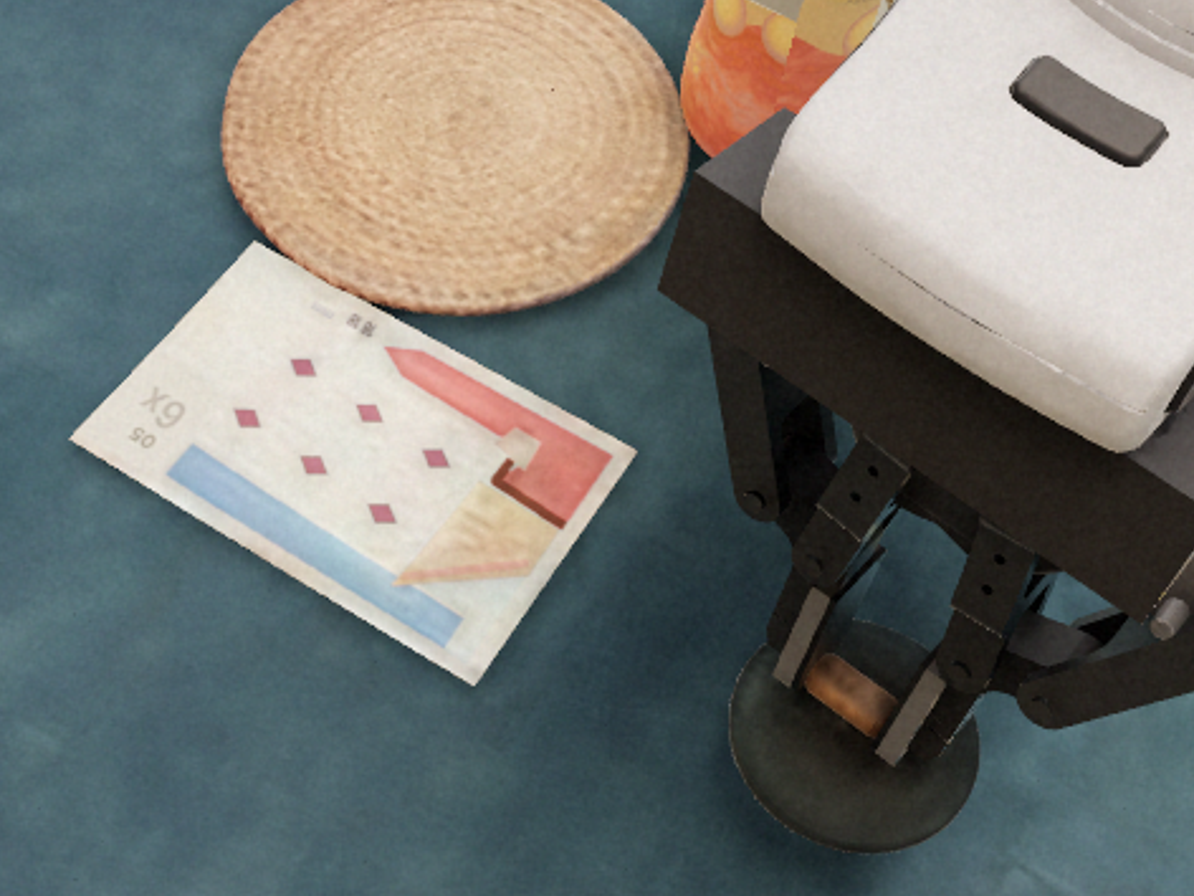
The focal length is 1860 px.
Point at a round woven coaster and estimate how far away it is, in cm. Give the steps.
Pixel: (535, 165)
Opposite edges: (222, 137), (687, 137)
Span in pixels = 687 - 222 = 465 px
True span: about 15.4 cm
Distance from the camera = focal length * true span / span in pixels = 1860 * 15.4 / 465 = 61.6 cm
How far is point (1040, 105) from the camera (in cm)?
25.4
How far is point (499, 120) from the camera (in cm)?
62.0
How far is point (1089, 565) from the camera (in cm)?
27.0
